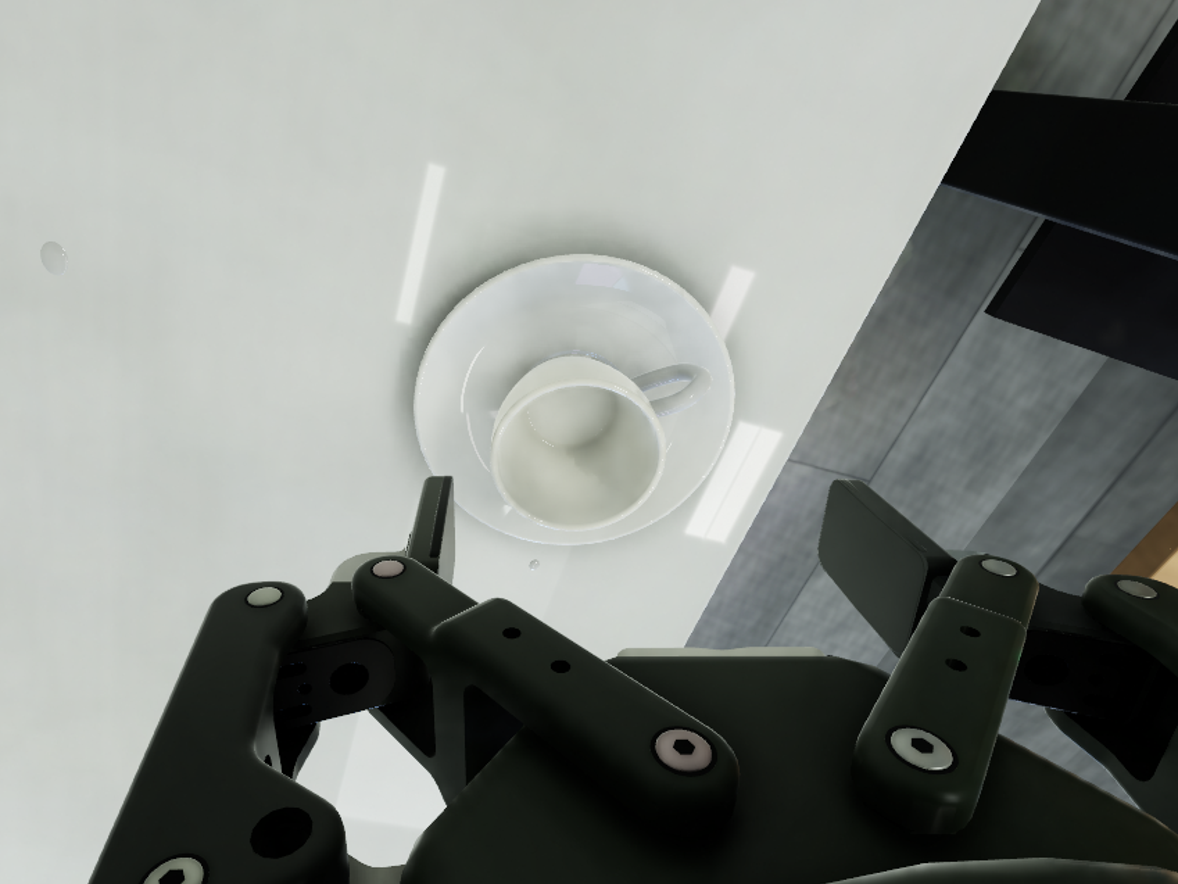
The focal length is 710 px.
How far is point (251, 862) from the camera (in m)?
0.067
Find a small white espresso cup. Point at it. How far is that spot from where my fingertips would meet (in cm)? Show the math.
Where the fingertips would meet: at (634, 494), depth ≈ 17.4 cm
Small white espresso cup: at (561, 478), depth ≈ 28.8 cm
Forward = object depth - fingertip depth = 28.8 - 17.4 = 11.4 cm
Right of the fingertips ≈ -1.1 cm
Down from the fingertips ≈ -0.2 cm
Distance = √(forward² + right² + down²) = √(11.4² + (-1.1)² + (-0.2)²) = 11.5 cm
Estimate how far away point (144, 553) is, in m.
0.338
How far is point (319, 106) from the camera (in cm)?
24.3
